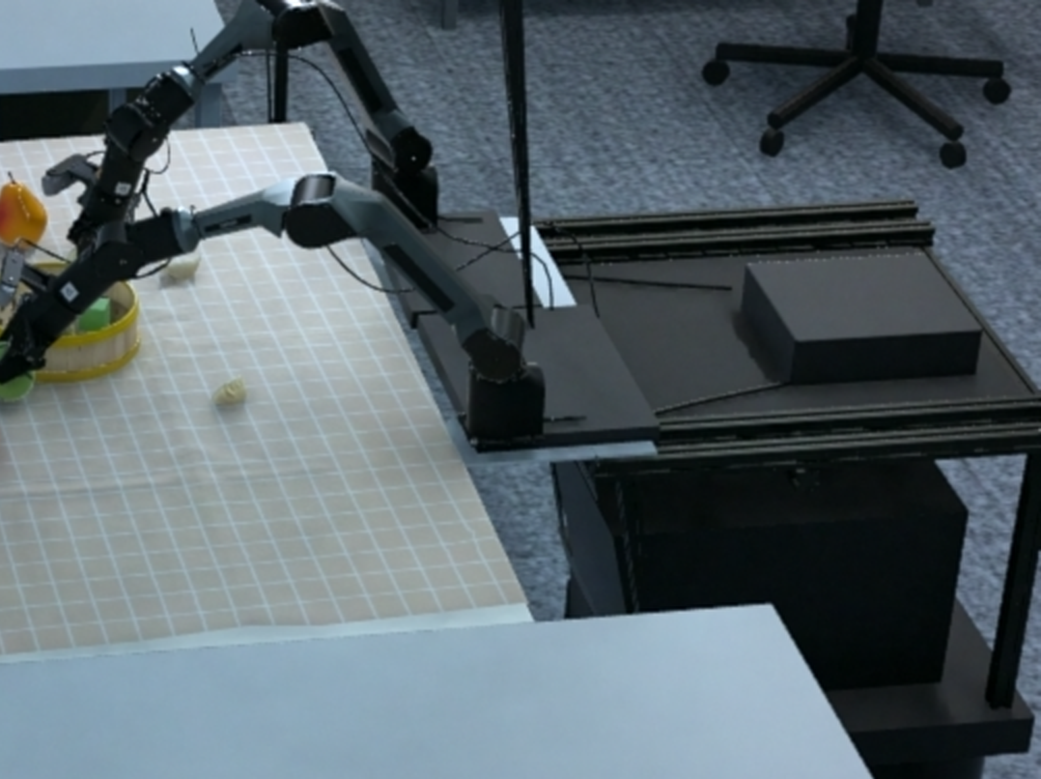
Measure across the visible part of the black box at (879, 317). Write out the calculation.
True span ~ 28.8 cm
Endpoints: (752, 326), (970, 312)
Span in the image = sqrt((970 - 752)**2 + (326 - 312)**2) = 218 px
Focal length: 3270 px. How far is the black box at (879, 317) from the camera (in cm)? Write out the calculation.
Depth = focal length * true span / span in the image = 3270 * 28.8 / 218 = 432.0 cm
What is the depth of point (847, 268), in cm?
447.8
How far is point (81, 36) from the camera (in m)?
5.249
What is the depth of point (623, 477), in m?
4.119
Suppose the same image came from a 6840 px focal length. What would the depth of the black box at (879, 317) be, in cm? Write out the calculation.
Depth = focal length * true span / span in the image = 6840 * 28.8 / 218 = 903.6 cm
